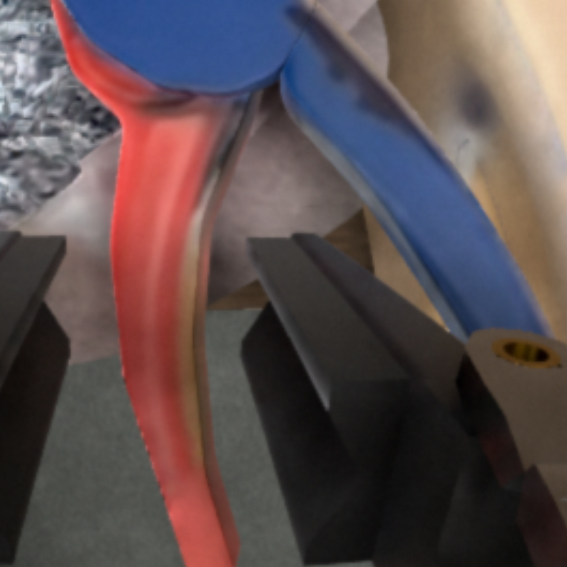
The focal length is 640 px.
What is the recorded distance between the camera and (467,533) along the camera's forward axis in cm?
4.7

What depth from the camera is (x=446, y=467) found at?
49 millimetres

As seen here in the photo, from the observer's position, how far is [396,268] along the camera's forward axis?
19.6cm

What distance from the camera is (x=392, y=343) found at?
2.47 inches

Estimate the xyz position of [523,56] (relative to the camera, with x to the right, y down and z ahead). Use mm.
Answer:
(53, -48, 127)

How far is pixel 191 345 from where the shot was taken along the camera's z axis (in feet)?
0.352

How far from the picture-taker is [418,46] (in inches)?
6.40

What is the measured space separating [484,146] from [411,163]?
2.01 inches

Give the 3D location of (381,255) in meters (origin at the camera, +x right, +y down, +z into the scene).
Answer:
(0.032, -0.009, 0.203)

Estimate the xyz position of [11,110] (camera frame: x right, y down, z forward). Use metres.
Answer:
(-0.056, -0.037, 0.122)

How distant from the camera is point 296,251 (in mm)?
98

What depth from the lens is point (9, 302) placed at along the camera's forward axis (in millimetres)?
67

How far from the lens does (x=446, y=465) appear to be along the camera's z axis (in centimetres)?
4.9
